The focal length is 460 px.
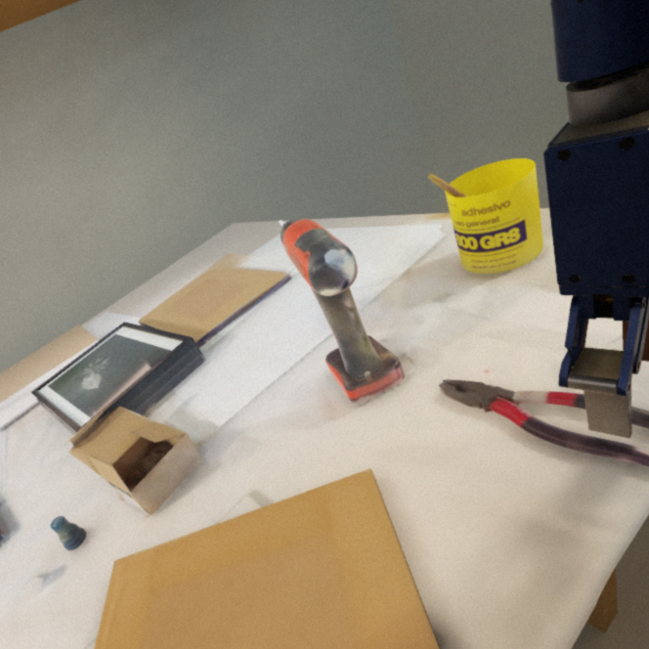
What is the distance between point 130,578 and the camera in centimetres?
38.2

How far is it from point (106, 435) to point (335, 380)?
29.4cm

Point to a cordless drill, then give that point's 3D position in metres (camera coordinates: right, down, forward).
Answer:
(316, 253), at (-0.011, -0.060, 0.411)

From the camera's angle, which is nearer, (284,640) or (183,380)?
(284,640)

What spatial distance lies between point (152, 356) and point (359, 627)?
1.680 ft

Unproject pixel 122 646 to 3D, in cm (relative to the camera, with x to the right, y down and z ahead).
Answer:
(-16.3, 25.9, 32.8)

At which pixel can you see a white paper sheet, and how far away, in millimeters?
[259, 363], 643 millimeters

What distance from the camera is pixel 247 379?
2.025 ft

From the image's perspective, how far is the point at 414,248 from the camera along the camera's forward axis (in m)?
0.770

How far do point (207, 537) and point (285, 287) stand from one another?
507mm

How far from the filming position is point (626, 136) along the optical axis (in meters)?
0.218

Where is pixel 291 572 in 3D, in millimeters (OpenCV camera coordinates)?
(-27, 194, 341)

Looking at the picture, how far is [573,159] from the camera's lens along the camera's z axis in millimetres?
233

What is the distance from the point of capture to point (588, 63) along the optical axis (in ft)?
0.739

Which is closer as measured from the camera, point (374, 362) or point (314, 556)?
point (314, 556)

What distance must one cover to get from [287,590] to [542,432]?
0.235 meters

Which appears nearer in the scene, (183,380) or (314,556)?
(314,556)

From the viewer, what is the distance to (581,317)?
0.915ft

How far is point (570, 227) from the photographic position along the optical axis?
25.2cm

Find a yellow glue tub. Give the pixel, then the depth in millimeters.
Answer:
[501, 200], 574 millimeters
